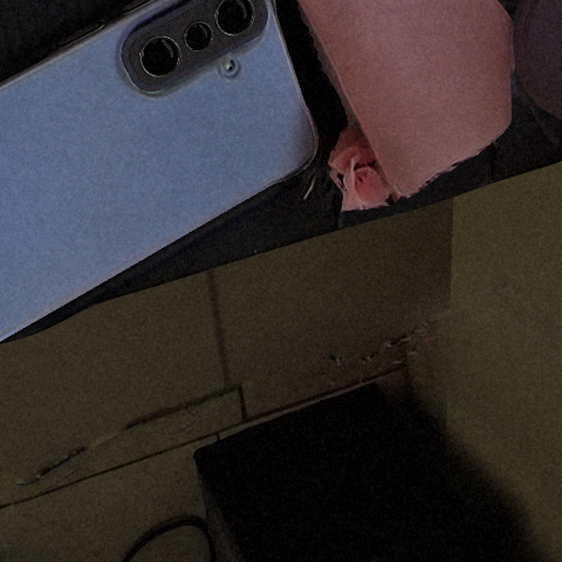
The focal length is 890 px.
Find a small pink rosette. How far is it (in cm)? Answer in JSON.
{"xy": [358, 186], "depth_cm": 34.1}
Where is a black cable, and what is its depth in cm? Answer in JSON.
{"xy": [137, 546], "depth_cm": 143.0}
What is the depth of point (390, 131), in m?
0.327
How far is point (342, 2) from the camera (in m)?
0.311
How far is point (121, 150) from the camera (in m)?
0.313
